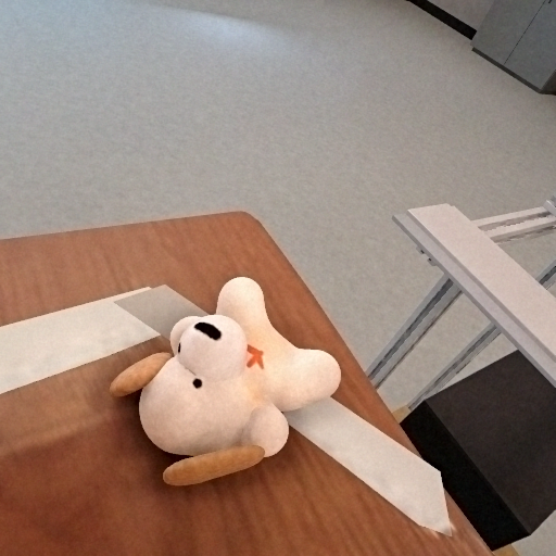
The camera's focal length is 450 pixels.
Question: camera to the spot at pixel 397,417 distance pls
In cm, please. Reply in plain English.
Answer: The spot at pixel 397,417 is at a depth of 86.3 centimeters.

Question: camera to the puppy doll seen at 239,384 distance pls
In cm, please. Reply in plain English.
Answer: The puppy doll seen at 239,384 is at a depth of 13.4 centimeters.

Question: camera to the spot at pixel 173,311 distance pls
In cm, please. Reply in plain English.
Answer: The spot at pixel 173,311 is at a depth of 17.9 centimeters.

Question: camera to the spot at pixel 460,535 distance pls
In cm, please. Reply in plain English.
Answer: The spot at pixel 460,535 is at a depth of 15.2 centimeters.

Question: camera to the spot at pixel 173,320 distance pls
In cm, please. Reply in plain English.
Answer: The spot at pixel 173,320 is at a depth of 17.6 centimeters.

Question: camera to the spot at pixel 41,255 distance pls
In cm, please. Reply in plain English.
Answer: The spot at pixel 41,255 is at a depth of 17.8 centimeters.

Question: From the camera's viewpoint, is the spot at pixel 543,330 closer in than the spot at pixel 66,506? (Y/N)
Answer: N.

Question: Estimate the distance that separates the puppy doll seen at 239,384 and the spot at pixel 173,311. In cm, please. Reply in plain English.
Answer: The Euclidean distance from the puppy doll seen at 239,384 to the spot at pixel 173,311 measures 5.8 centimeters.

